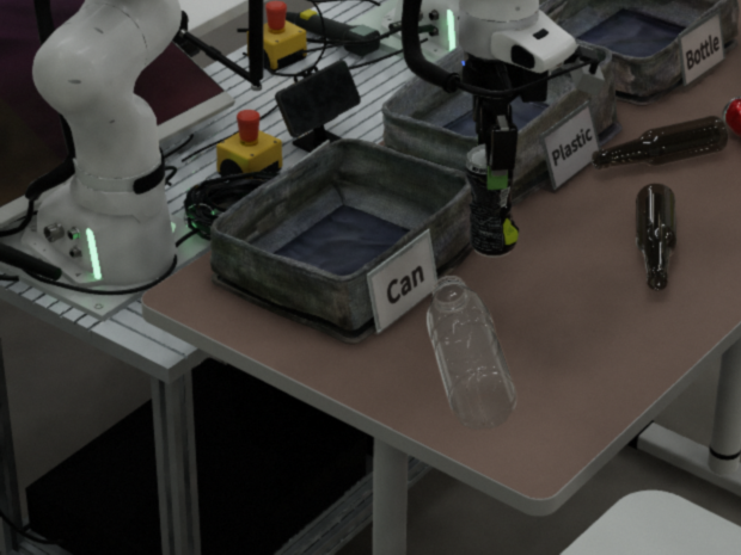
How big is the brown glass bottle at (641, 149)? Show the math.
Actual span ≈ 19.8 cm
Edge pixels: (591, 161), (727, 131)
Span in the image = √((727 − 591)² + (161 − 131)²) = 139 px
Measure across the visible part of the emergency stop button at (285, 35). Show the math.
Actual span ≈ 10.5 cm
Edge pixels: (285, 3), (285, 67)
Span in the image = 67 − 3 = 64 px
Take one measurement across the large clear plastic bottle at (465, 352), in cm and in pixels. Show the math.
Actual span ≈ 7.4 cm
Edge pixels: (437, 362), (499, 342)
Span in the image = √((499 − 437)² + (362 − 342)²) = 65 px
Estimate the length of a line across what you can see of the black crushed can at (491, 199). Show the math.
Actual span ≈ 4.9 cm
Edge pixels: (470, 202), (511, 198)
Span in the image = √((511 − 470)² + (202 − 198)²) = 41 px
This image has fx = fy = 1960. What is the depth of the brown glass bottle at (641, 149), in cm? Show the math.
Distance = focal length × actual span / span in the image = 1960 × 19.8 / 139 = 279.2 cm
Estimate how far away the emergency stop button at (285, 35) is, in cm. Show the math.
Distance = focal length × actual span / span in the image = 1960 × 10.5 / 64 = 321.6 cm
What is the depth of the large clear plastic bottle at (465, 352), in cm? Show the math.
Distance = focal length × actual span / span in the image = 1960 × 7.4 / 65 = 223.1 cm
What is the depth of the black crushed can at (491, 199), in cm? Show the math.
Distance = focal length × actual span / span in the image = 1960 × 4.9 / 41 = 234.2 cm
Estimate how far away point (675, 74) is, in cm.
285.3
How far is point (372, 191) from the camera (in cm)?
257.6
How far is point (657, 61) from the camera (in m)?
2.82
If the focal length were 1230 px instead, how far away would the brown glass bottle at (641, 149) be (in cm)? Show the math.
Distance = focal length × actual span / span in the image = 1230 × 19.8 / 139 = 175.2 cm
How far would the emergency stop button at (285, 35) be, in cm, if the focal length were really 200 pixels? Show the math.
Distance = focal length × actual span / span in the image = 200 × 10.5 / 64 = 32.8 cm
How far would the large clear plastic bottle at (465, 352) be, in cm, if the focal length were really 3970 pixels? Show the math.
Distance = focal length × actual span / span in the image = 3970 × 7.4 / 65 = 452.0 cm
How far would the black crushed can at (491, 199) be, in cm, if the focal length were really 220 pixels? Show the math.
Distance = focal length × actual span / span in the image = 220 × 4.9 / 41 = 26.3 cm
